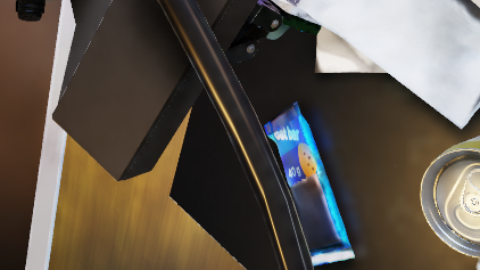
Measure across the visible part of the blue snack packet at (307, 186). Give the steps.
True size ≈ 14.3 cm
Edges: (281, 111), (334, 261)
Size in pixels = √((334 - 281)² + (261 - 111)²) = 159 px
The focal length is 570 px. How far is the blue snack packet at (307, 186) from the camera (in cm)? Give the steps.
Depth = focal length · true size / size in pixels = 570 · 14.3 / 159 = 51.3 cm
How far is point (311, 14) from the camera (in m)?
0.482
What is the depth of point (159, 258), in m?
2.012
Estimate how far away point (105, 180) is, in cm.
222.7
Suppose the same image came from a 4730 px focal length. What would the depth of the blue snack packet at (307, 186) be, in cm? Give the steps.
Depth = focal length · true size / size in pixels = 4730 · 14.3 / 159 = 425.4 cm
